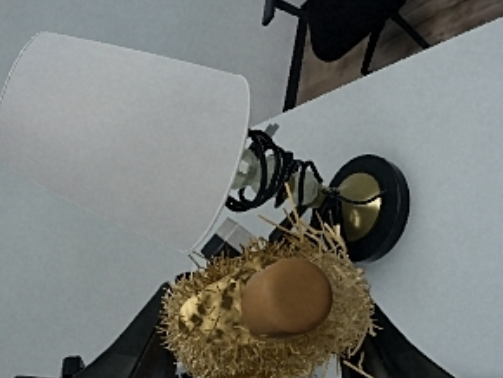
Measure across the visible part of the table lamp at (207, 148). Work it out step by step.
True size ≈ 14.3 cm
Opposite edges: (166, 244), (240, 74)
Apparent size = √((240 - 166)² + (244 - 74)²) = 185 px
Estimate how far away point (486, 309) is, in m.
0.214
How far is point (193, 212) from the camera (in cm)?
22.1
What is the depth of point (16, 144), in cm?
18.7
